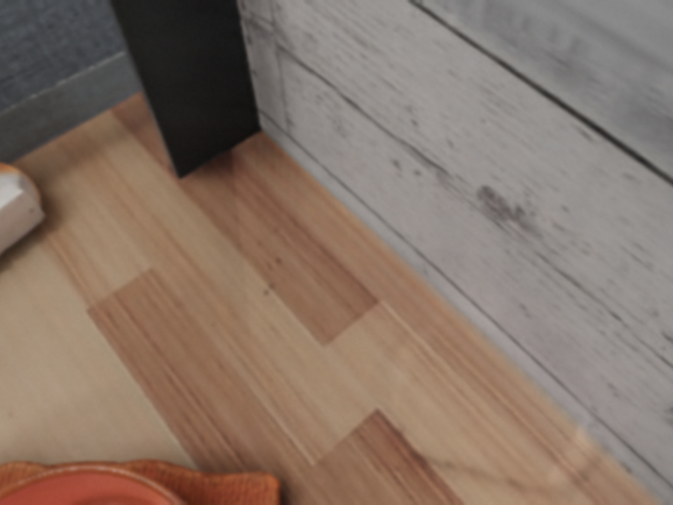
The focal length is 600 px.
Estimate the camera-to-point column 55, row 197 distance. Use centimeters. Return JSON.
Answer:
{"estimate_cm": 27.2}
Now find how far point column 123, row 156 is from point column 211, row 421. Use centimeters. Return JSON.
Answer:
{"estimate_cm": 13.4}
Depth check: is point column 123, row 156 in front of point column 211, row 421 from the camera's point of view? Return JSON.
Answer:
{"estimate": false}
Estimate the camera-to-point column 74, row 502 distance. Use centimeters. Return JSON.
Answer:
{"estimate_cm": 19.6}
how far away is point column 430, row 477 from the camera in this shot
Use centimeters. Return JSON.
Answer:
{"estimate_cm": 20.7}
